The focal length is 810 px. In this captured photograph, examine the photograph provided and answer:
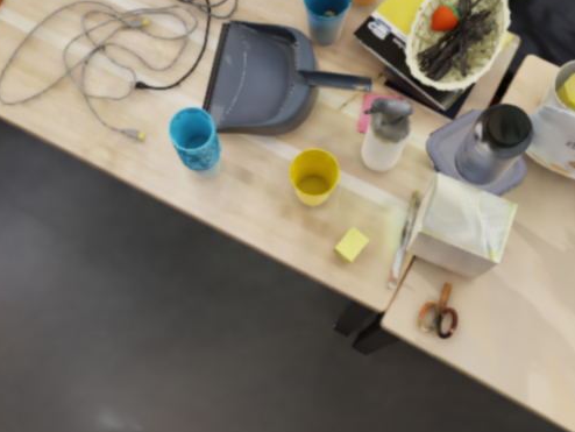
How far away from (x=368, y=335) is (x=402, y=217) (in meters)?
0.455

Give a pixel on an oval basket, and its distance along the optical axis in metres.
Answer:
(425, 13), 1.495 metres

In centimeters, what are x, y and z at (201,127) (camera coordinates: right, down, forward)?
(-14.8, -15.3, 139.3)

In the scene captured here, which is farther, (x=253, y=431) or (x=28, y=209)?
(x=28, y=209)

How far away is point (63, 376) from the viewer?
2419 millimetres

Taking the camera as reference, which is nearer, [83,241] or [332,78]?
[332,78]

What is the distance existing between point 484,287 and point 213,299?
3.727 ft

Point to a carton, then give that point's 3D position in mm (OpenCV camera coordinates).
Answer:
(475, 241), at (294, 40, 1293)

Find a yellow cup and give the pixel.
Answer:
[312, 165]

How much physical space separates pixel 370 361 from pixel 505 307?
97.6cm

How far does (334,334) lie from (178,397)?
50.3 cm

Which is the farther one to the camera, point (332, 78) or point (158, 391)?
point (158, 391)

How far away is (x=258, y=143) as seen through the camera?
5.091ft

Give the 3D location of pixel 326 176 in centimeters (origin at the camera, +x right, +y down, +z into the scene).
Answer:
(7.1, -7.3, 150.7)

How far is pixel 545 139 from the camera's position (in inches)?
54.30

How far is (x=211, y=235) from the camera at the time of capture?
2.503 metres

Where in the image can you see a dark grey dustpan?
(277, 71)

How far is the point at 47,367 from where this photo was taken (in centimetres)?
242.6

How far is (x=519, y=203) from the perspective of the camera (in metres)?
1.524

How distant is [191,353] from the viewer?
2427 millimetres

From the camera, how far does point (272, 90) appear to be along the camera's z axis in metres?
1.567
